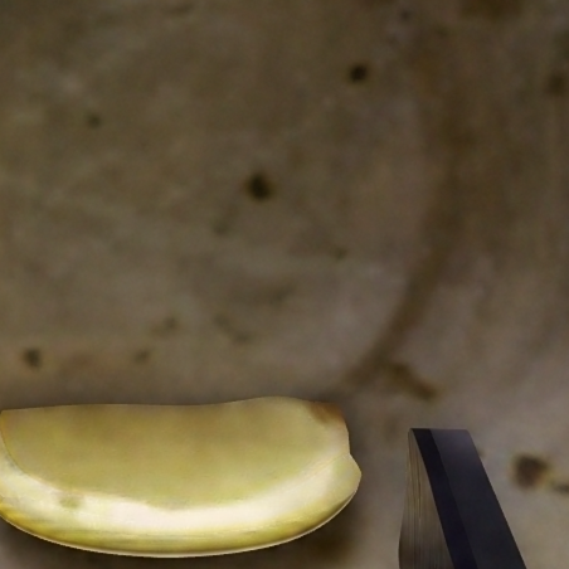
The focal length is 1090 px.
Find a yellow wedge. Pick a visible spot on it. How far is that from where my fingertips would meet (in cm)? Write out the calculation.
Where the fingertips would meet: pixel (167, 468), depth: about 14.5 cm
Yellow wedge: pixel (207, 484), depth: about 15.4 cm
Ahead = object depth - fingertip depth = 15.4 - 14.5 = 0.9 cm
Right of the fingertips: about 0.6 cm
Down from the fingertips: about 0.5 cm
Total distance = sqrt(ahead^2 + right^2 + down^2) = sqrt(0.9^2 + 0.6^2 + 0.5^2) = 1.2 cm
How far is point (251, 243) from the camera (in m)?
0.15
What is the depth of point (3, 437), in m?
0.16
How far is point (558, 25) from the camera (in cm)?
14.1
